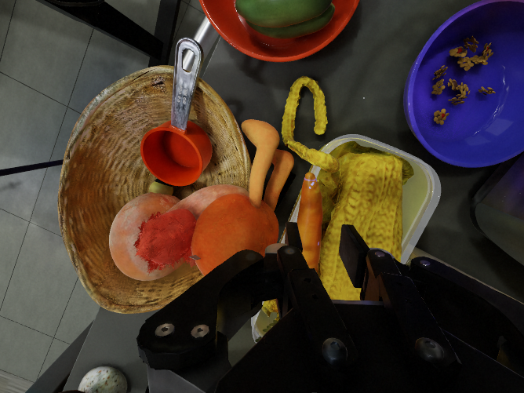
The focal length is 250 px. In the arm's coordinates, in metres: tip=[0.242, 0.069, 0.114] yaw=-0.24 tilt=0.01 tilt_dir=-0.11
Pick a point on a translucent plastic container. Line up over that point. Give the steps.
Translucent plastic container: at (420, 208)
Spot straight below the gripper: (309, 214)
Offset right in the picture ≈ 0.109 m
Offset up in the picture ≈ 0.000 m
Picture right, in the arm's axes = (cos(yaw), sin(yaw)) = (cos(-0.24), sin(-0.24)) = (0.971, -0.238)
Picture up, in the arm's axes = (-sin(yaw), cos(yaw)) = (0.238, 0.971)
Move = offset right * picture right + offset up * picture up = 0.109 * (0.971, -0.238) + 0.000 * (0.238, 0.971) = (0.106, -0.026) m
New position = tip + move = (0.242, 0.069) + (0.106, -0.026) = (0.348, 0.043) m
Distance to move = sqrt(0.106^2 + (-0.026)^2) = 0.109 m
Lined up before the move (within 0.02 m)? 0.109 >= 0.02, so no
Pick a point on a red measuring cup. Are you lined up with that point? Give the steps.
Red measuring cup: at (172, 154)
Spot straight below the gripper: (309, 214)
Offset right in the picture ≈ -0.140 m
Offset up in the picture ≈ 0.036 m
Picture right, in the arm's axes = (cos(yaw), sin(yaw)) = (cos(-0.24), sin(-0.24)) = (0.971, -0.238)
Picture up, in the arm's axes = (-sin(yaw), cos(yaw)) = (0.238, 0.971)
Move = offset right * picture right + offset up * picture up = -0.140 * (0.971, -0.238) + 0.036 * (0.238, 0.971) = (-0.127, 0.068) m
New position = tip + move = (0.242, 0.069) + (-0.127, 0.068) = (0.115, 0.137) m
Distance to move = sqrt((-0.127)^2 + 0.068^2) = 0.144 m
Lined up (within 0.02 m)? 0.144 >= 0.02, so no
